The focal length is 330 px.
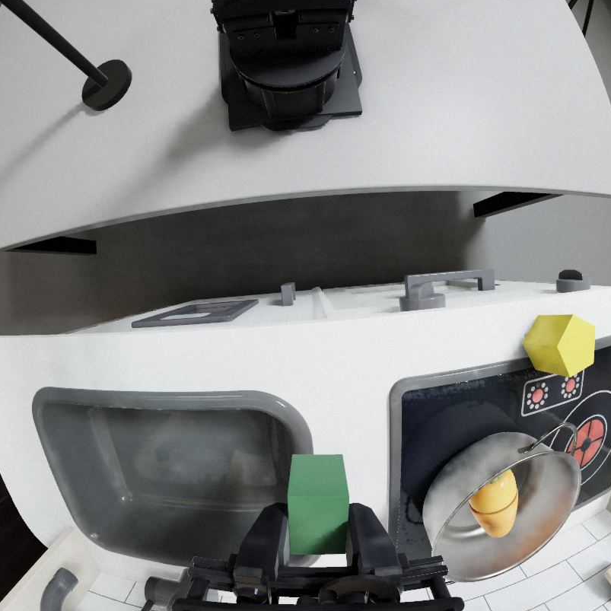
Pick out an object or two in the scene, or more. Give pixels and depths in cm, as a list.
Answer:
- silver pot (467,550): 19.3 cm
- green block (329,497): 12.1 cm
- yellow block (545,345): 16.8 cm

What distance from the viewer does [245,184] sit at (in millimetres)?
304

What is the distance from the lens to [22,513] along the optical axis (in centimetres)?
22.9

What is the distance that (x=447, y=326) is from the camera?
198 mm

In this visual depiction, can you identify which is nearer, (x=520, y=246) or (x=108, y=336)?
(x=108, y=336)

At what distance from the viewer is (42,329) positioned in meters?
0.78

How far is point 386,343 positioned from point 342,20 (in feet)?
0.77

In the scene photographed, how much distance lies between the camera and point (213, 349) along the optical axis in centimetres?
20.2

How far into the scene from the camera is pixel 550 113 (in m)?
0.28

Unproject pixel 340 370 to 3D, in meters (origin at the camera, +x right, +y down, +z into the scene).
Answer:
(0.022, 0.040, 0.202)

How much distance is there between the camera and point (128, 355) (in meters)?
0.20

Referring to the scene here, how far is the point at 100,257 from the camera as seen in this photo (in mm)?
750

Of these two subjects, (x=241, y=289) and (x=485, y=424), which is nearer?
(x=485, y=424)

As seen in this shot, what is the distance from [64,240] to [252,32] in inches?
26.66

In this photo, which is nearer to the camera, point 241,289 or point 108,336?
point 108,336

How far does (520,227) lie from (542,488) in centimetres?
74.3

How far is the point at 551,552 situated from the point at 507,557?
11.4 cm

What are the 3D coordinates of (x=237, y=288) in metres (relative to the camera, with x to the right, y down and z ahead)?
(-0.159, -0.038, 0.753)
